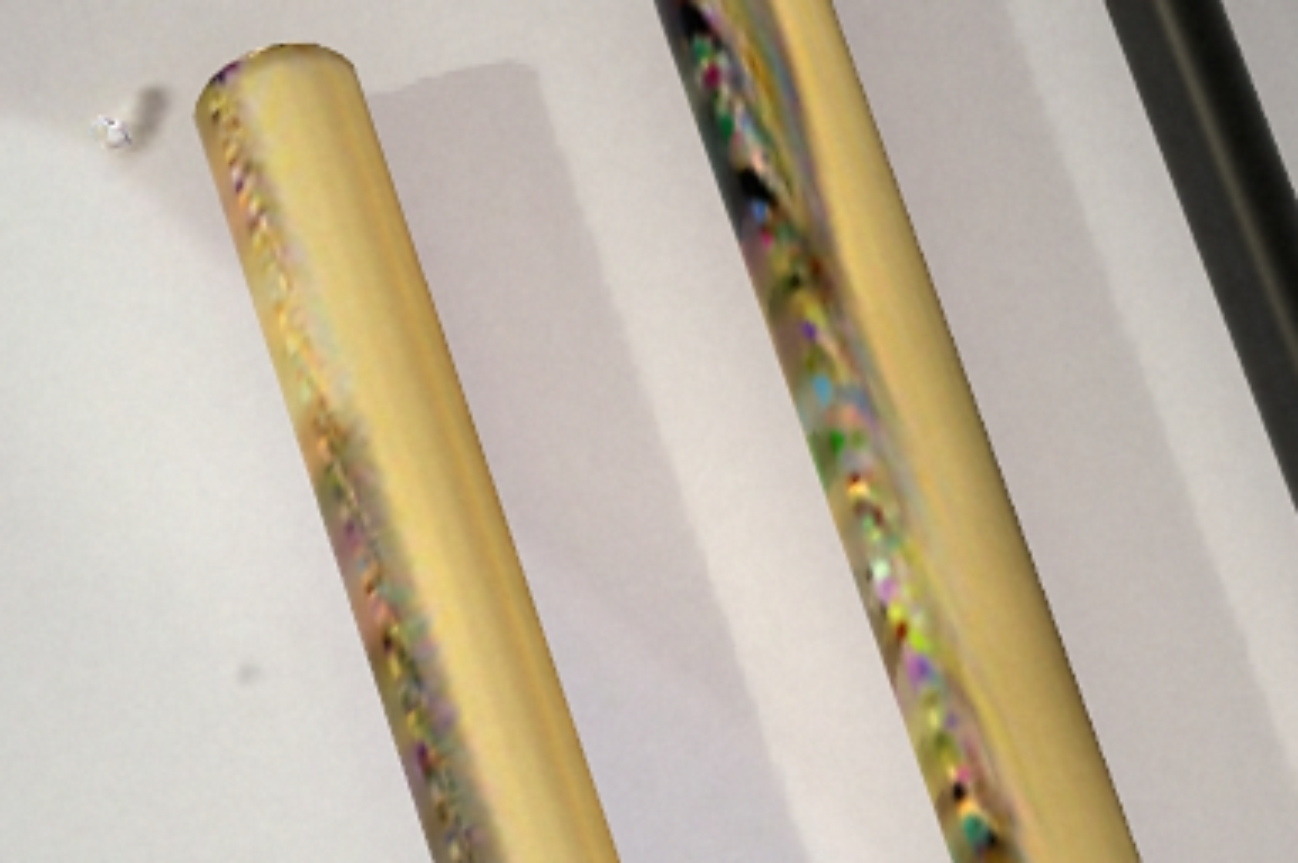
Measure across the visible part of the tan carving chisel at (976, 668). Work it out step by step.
True span ≈ 1.3 cm
Endpoints: (895, 697), (1061, 638)
Span in the image = sqrt((1061 - 895)^2 + (697 - 638)^2) = 176 px
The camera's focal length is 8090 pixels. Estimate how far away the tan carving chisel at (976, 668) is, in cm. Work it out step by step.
Distance from the camera = focal length * true span / span in the image = 8090 * 1.3 / 176 = 59.8 cm
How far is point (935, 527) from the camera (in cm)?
57.2
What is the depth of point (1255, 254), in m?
0.589
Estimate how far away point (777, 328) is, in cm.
58.5
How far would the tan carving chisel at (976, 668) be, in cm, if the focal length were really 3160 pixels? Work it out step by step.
Distance from the camera = focal length * true span / span in the image = 3160 * 1.3 / 176 = 23.3 cm
